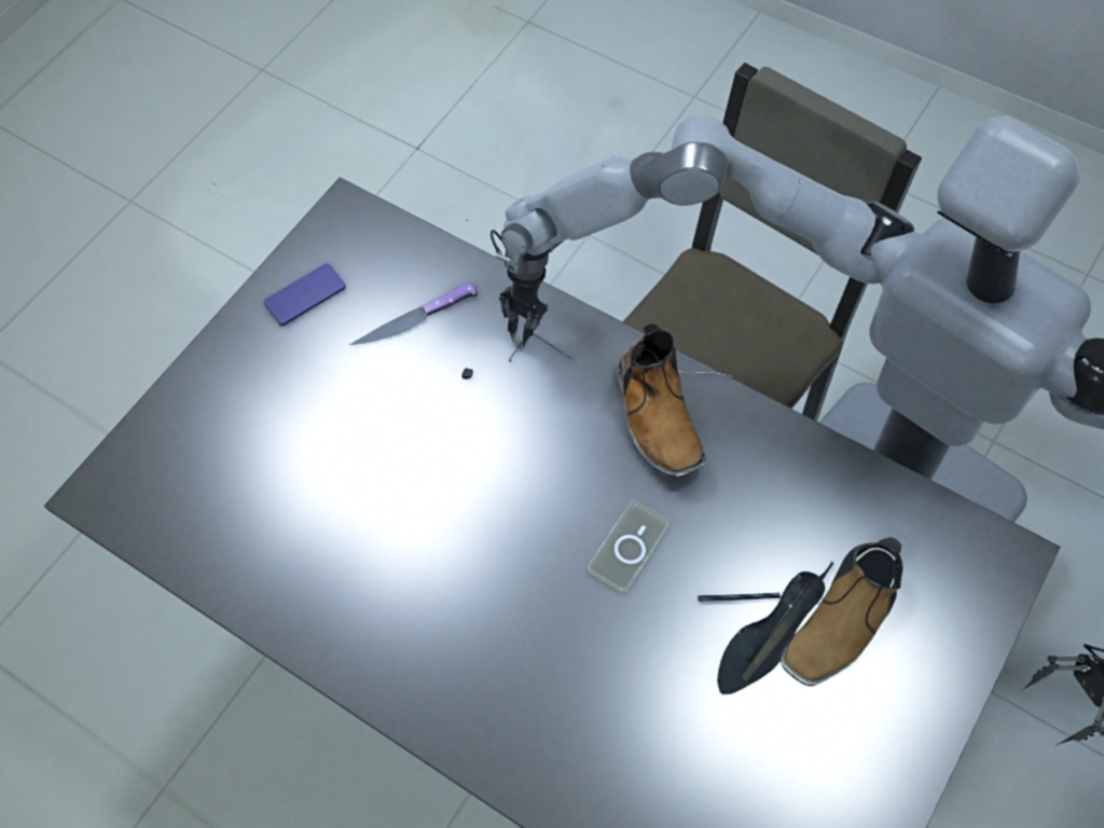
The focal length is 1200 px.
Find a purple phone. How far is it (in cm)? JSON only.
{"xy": [316, 290], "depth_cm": 240.6}
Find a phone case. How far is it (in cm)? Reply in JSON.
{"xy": [635, 520], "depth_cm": 215.3}
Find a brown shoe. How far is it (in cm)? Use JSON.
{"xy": [872, 588], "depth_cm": 195.5}
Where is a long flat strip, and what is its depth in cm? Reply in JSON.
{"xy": [812, 588], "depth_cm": 207.5}
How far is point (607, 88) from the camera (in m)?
3.665
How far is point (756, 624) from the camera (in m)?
2.046
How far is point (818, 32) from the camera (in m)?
3.722
